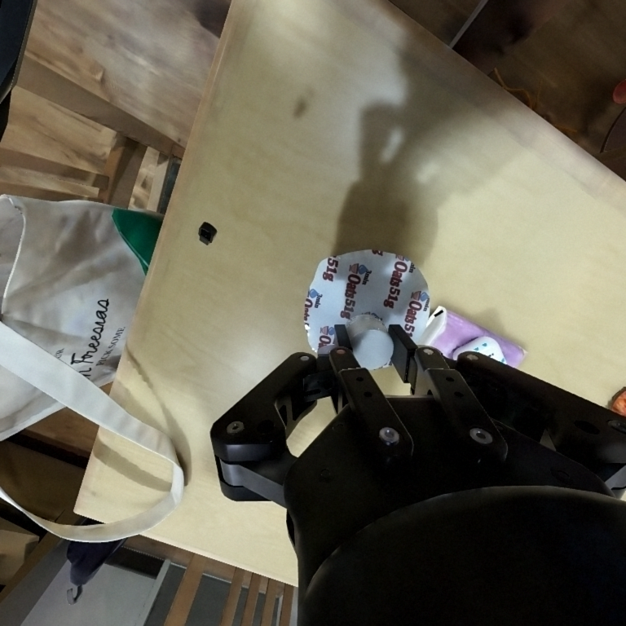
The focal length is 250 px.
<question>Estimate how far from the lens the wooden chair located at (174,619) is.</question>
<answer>approximately 0.472 m</answer>
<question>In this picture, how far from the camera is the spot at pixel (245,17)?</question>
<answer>approximately 0.194 m</answer>
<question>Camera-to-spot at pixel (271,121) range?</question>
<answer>approximately 0.217 m</answer>
